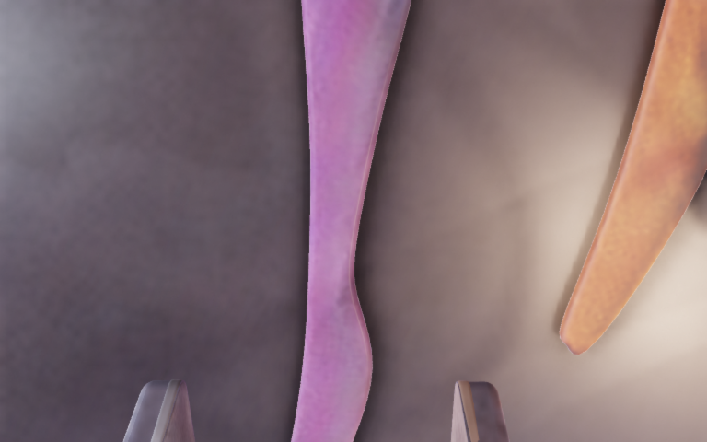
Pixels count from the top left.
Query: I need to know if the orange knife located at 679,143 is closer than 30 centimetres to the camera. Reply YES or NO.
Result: YES
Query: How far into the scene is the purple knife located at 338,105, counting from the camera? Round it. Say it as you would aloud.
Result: eighteen centimetres
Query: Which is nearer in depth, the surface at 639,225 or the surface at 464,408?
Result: the surface at 464,408
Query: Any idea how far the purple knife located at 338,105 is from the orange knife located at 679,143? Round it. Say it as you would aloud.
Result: nine centimetres
